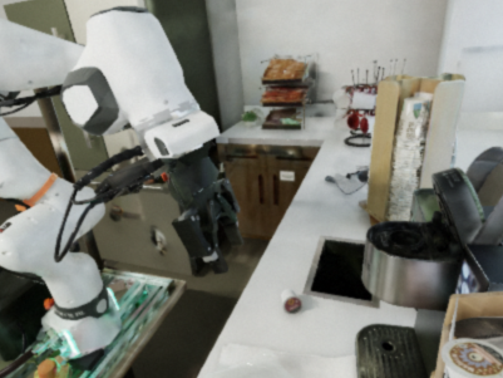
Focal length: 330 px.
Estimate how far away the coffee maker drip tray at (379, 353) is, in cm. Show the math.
Actual size ≈ 12.3 cm
Edges: (357, 376), (426, 371)
Apparent size = sqrt((426 - 357)^2 + (376 - 371)^2) = 69 px
Depth = focal length * actual size / apparent size = 330 * 12.3 / 69 = 58.8 cm
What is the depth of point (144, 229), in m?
2.226
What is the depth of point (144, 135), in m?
0.400
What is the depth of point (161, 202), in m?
2.065
